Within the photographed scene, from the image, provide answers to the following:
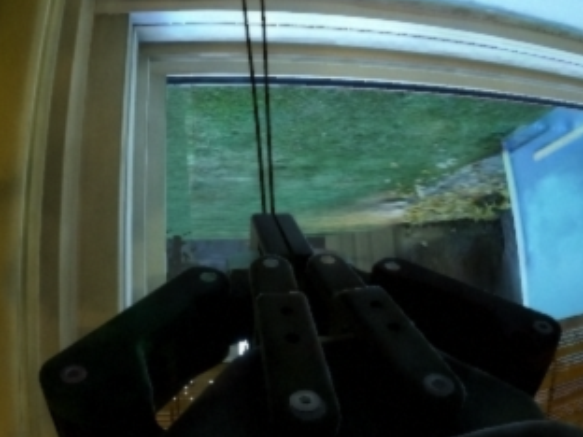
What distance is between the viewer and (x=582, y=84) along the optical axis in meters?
0.442

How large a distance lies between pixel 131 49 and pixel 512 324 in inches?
12.46

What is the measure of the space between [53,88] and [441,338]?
249 millimetres

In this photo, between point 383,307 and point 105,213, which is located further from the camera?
point 105,213

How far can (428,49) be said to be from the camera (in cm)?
39.1

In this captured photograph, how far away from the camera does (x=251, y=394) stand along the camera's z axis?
0.083 metres

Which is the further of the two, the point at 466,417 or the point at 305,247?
the point at 305,247

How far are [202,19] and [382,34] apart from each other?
0.153 m

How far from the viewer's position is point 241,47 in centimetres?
36.0

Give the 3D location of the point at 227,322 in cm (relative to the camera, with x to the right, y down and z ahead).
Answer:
(-1.7, 2.8, 11.9)

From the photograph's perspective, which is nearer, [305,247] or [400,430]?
[400,430]

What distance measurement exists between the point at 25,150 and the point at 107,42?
0.126 metres

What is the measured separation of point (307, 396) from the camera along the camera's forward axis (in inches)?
2.96

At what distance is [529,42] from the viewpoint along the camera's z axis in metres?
0.377

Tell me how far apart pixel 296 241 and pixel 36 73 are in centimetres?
18.6

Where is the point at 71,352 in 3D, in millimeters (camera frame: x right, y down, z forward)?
(-45, 28, 83)

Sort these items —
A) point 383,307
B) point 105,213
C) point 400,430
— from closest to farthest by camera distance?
point 400,430
point 383,307
point 105,213

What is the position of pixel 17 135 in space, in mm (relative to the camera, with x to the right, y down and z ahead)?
(-145, -45, 207)

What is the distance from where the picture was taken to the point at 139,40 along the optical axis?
1.113 ft

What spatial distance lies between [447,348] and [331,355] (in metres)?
0.046

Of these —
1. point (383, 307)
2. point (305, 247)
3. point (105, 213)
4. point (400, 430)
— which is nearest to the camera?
point (400, 430)

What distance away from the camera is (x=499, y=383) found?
0.088 m

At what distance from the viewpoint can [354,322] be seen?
10.0cm
